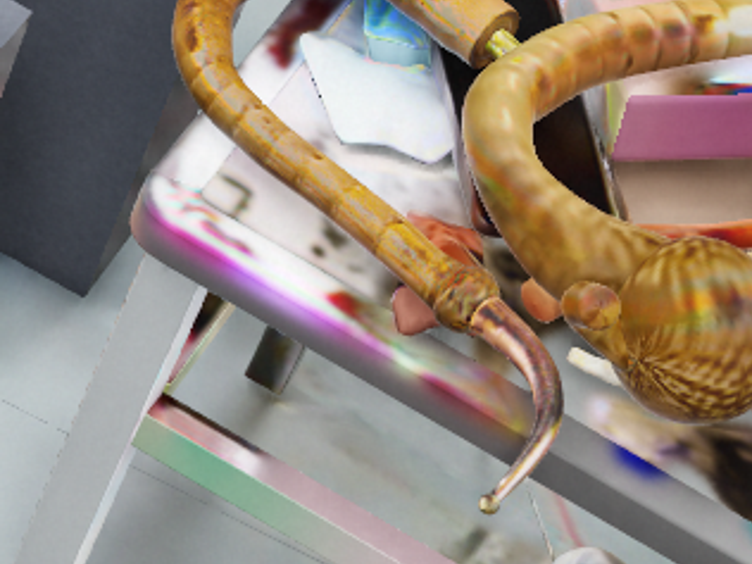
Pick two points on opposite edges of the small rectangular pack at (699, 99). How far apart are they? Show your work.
Actual span ≈ 5.3 cm
Edge pixels: (693, 64), (709, 159)
Span in the image = sqrt((709 - 693)^2 + (159 - 64)^2) = 96 px
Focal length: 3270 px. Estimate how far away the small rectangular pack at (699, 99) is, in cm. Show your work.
Depth = focal length * actual span / span in the image = 3270 * 5.3 / 96 = 180.5 cm
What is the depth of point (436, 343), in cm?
160.7
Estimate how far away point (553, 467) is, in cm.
159.7
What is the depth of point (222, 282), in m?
1.60
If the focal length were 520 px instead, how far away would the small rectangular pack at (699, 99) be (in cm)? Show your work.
Depth = focal length * actual span / span in the image = 520 * 5.3 / 96 = 28.7 cm
